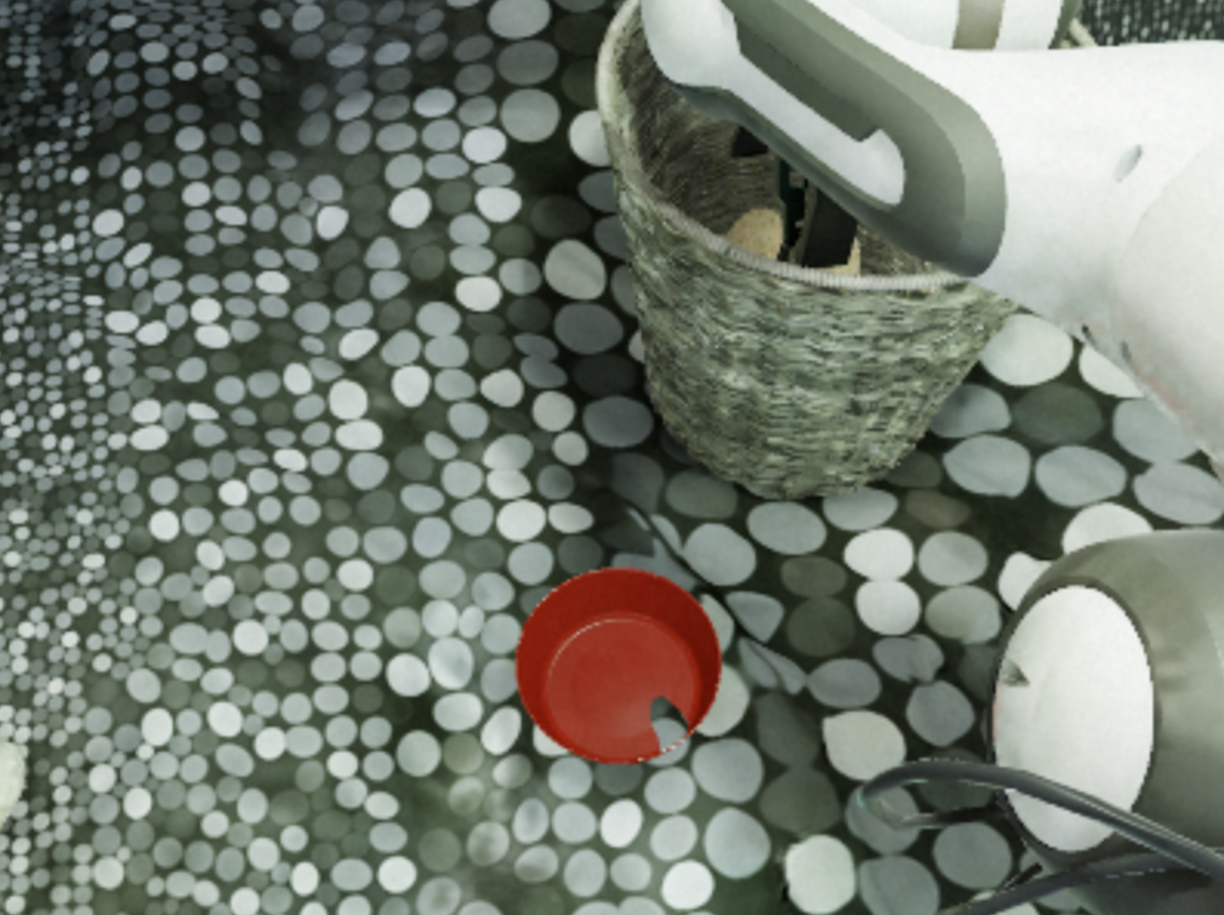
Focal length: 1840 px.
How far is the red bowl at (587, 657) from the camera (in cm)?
108.2
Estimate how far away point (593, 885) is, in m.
1.054
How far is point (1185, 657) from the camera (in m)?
0.444
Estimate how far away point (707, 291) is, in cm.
98.3
